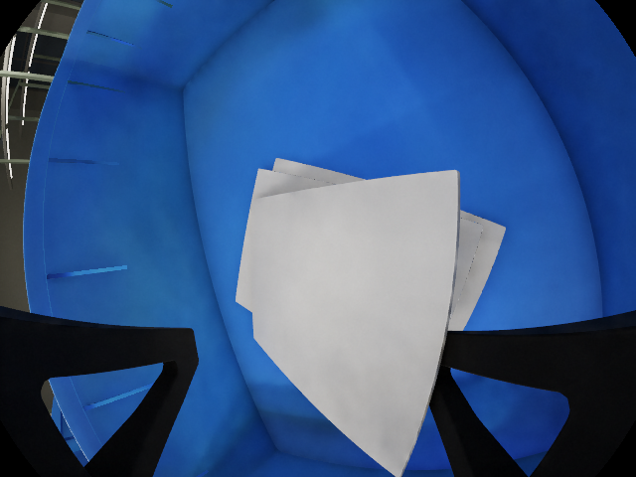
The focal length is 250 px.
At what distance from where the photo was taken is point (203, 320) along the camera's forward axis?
20.3 cm

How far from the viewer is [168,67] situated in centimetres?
21.0

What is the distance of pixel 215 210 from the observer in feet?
0.709

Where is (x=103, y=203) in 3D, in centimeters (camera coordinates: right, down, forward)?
(-17.7, -2.9, 15.4)

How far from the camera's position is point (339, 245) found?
0.310 feet

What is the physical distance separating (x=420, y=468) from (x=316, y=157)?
0.248m

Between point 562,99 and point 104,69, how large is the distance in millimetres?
380

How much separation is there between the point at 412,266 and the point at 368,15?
0.601 feet

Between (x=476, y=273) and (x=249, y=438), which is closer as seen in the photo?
(x=476, y=273)

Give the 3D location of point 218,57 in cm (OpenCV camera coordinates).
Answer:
(-11.2, -20.3, 21.6)

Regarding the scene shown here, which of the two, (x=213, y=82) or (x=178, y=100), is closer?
(x=213, y=82)

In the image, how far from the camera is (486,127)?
0.346 ft

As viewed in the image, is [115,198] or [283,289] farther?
[115,198]

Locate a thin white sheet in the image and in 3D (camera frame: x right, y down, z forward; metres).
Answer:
[359,286], at (0.014, 0.017, 0.085)

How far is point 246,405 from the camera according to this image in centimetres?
20.2

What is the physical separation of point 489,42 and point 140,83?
0.331m

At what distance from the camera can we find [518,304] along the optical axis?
102 mm

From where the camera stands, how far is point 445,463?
0.117 meters
